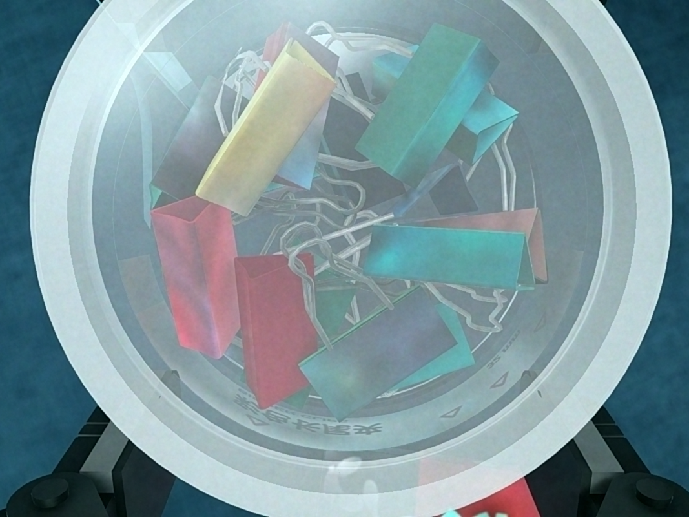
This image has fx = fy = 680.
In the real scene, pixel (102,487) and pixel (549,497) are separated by 77 millimetres, point to point.
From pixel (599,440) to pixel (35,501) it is 89 millimetres.
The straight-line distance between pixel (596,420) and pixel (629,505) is 32 millimetres.
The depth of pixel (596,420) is 128 millimetres.
